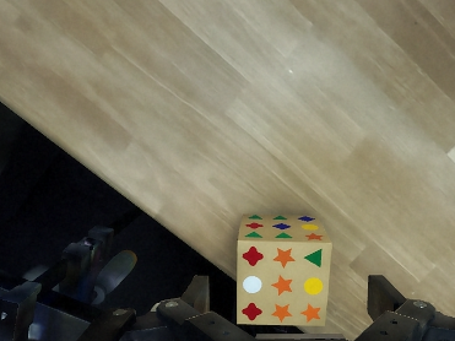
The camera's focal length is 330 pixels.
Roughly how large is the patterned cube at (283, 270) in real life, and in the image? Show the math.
Physical size ~ 7.6 cm
Edges: (282, 324), (285, 214)
Apparent size = sqrt((285 - 282)**2 + (324 - 214)**2) = 110 px
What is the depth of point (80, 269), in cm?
29.2
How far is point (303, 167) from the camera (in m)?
0.238
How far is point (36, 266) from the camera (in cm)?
105.4
